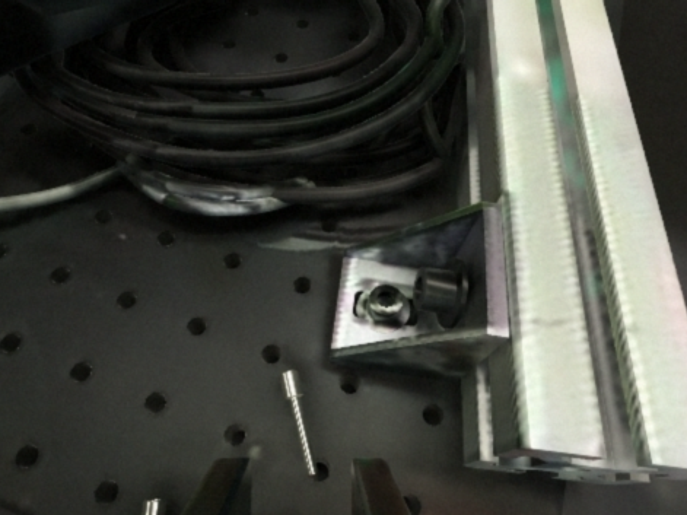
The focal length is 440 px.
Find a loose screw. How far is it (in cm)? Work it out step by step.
Position in the image: (293, 394)
Edge pixels: (287, 370), (313, 475)
Apparent span = sqrt((313 - 287)**2 + (475 - 370)**2) = 108 px
Real span ~ 2.9 cm
Depth = focal length * real span / apparent span = 440 * 2.9 / 108 = 11.8 cm
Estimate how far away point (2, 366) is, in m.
0.132
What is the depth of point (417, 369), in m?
0.124
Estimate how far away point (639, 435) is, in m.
0.088
